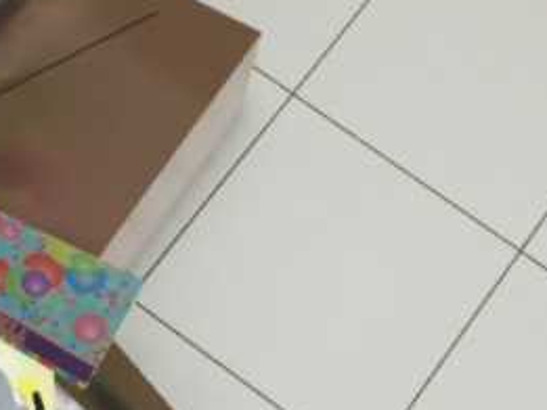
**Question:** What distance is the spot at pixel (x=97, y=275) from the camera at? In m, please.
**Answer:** Approximately 1.43 m.

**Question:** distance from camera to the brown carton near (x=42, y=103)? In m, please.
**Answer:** Approximately 1.49 m.

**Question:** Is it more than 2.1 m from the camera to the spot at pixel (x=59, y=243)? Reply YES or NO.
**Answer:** NO.

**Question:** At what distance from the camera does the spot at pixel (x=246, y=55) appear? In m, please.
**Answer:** Approximately 1.54 m.

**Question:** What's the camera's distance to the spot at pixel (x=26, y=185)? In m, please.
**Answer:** Approximately 1.46 m.

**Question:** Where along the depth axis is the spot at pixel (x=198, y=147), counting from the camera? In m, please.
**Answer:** Approximately 1.60 m.

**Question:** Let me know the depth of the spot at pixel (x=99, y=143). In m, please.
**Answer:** Approximately 1.49 m.

